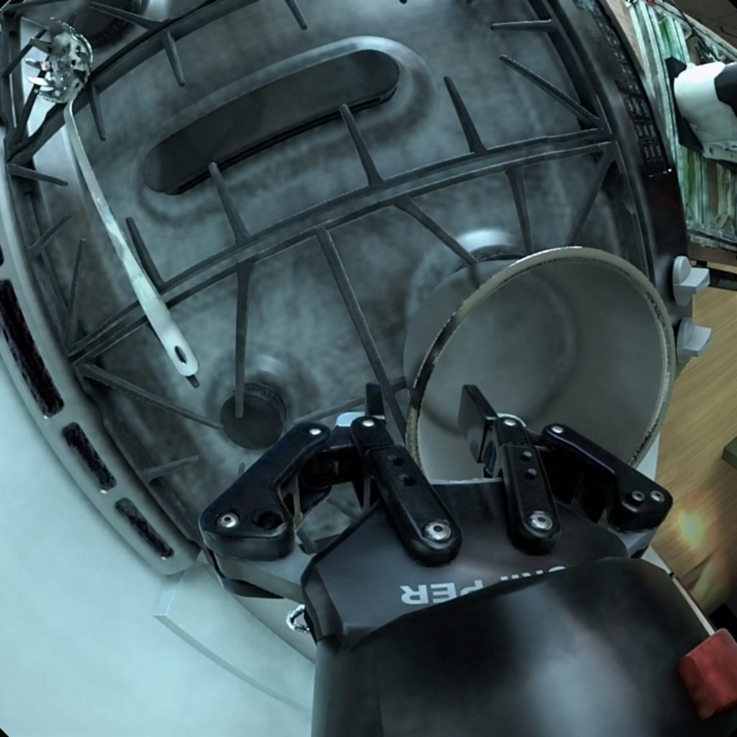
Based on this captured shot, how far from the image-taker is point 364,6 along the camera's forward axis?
21.2 centimetres

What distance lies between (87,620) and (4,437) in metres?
0.190

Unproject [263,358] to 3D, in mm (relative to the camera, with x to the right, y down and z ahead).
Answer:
(-99, -9, 323)

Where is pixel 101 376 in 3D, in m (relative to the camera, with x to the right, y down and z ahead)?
(-0.230, 0.007, 0.247)

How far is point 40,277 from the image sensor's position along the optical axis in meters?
0.216

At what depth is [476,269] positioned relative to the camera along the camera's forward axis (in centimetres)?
19.2

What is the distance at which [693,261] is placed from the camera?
3.774ft

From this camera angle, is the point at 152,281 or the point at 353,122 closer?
the point at 353,122

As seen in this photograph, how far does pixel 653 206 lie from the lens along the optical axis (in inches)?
9.15

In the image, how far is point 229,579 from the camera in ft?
0.250

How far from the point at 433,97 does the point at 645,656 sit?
36.0 cm

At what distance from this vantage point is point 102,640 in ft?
0.667

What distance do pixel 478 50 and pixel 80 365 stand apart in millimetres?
470

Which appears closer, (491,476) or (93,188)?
(491,476)

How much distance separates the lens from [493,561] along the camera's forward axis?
68 mm

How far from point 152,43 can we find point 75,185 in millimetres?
171

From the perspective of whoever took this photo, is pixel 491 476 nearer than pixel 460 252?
Yes
